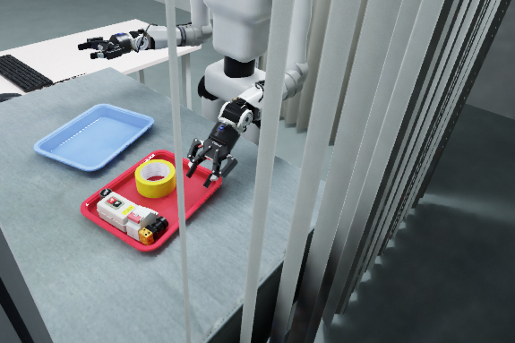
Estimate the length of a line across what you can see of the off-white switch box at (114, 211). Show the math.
Physical size ≈ 7.1 cm
Edge pixels: (109, 222), (123, 197)
Size in the image = √((123 − 109)² + (222 − 197)²) = 29 px
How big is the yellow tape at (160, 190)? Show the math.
Physical size ≈ 10.8 cm
Edge pixels: (135, 178), (175, 178)
Size in the image = 175 − 135 = 40 px
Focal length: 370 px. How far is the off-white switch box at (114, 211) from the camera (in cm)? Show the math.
Depth = focal length × physical size ÷ size in the image = 370 × 7.1 ÷ 29 = 90.6 cm
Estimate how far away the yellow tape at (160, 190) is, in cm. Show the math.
Depth = focal length × physical size ÷ size in the image = 370 × 10.8 ÷ 40 = 99.9 cm
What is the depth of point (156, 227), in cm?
89.0
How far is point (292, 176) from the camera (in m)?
1.115
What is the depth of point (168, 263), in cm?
84.2
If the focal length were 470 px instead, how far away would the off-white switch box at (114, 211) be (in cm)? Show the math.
Depth = focal length × physical size ÷ size in the image = 470 × 7.1 ÷ 29 = 115.1 cm
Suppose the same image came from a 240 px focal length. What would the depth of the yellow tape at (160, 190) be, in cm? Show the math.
Depth = focal length × physical size ÷ size in the image = 240 × 10.8 ÷ 40 = 64.8 cm
